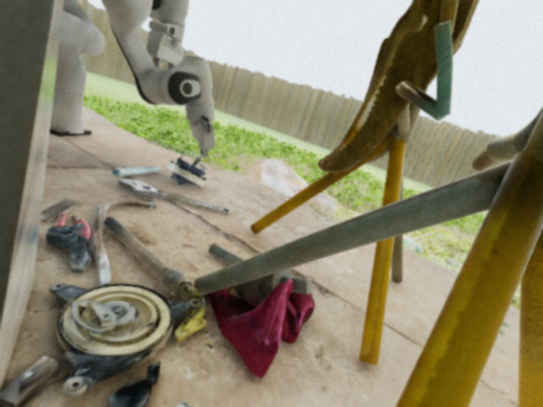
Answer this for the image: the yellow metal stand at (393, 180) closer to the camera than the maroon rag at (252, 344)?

no

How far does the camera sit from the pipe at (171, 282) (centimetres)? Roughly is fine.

45 cm

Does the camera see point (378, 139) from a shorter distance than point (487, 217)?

no

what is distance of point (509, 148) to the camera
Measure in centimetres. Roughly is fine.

27 cm

